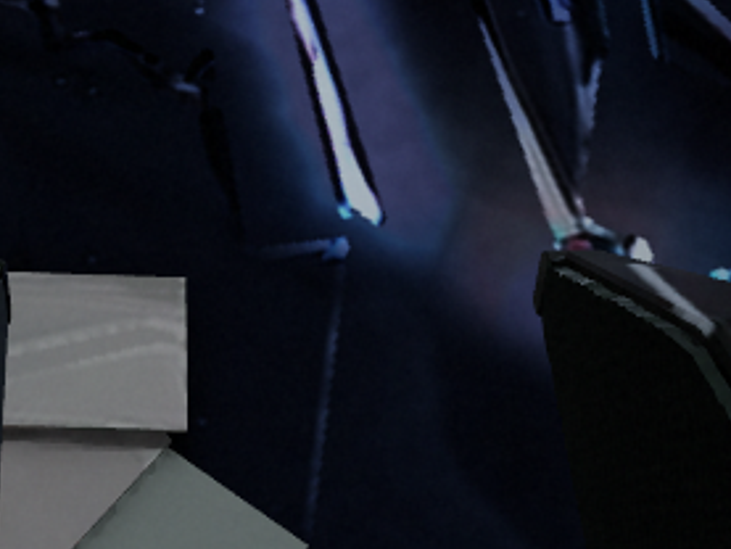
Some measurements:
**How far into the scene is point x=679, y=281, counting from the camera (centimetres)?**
9.2 centimetres

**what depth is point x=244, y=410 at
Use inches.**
10.4 inches

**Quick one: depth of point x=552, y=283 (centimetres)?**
10.5 centimetres

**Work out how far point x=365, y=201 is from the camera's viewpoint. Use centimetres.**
28.9 centimetres

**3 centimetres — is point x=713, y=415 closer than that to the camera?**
No

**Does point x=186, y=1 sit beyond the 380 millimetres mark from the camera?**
No

